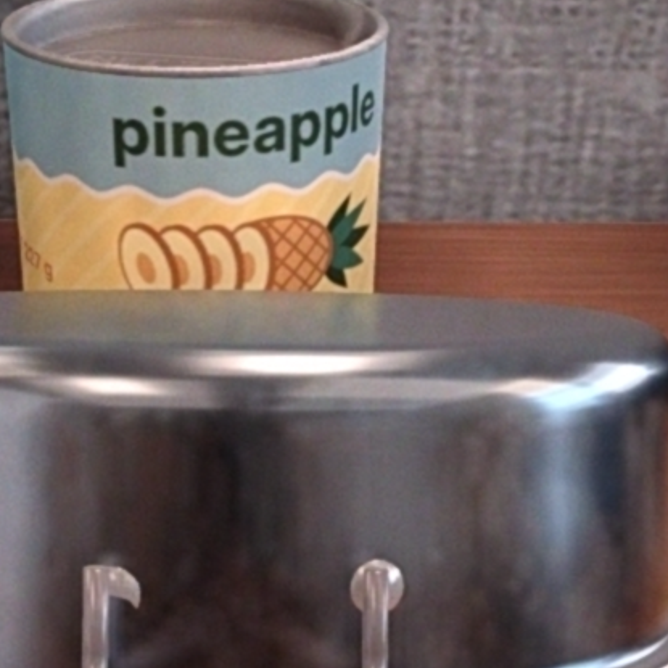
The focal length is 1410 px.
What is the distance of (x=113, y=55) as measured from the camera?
25.3 centimetres

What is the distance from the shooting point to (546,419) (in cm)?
11.2

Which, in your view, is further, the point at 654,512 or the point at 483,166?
the point at 483,166

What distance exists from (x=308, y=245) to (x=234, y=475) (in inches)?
5.33

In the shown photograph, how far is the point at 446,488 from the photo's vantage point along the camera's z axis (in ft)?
0.351

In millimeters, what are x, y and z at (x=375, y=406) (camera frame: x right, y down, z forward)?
(3, 5, 105)

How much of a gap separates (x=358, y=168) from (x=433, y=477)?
0.139 metres

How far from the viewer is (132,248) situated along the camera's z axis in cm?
22.9

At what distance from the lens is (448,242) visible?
0.310m

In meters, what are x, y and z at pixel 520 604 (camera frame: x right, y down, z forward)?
(0.015, 0.021, 0.111)

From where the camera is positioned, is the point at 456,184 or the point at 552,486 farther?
the point at 456,184

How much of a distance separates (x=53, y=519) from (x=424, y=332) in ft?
0.118

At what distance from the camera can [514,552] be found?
110mm

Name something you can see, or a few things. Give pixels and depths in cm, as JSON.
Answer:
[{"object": "silver metal pan", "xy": [108, 457], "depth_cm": 10.3}]

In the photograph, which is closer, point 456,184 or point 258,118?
point 258,118

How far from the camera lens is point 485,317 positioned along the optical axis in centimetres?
14.0

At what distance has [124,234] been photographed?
0.228 meters

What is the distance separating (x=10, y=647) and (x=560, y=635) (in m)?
0.044
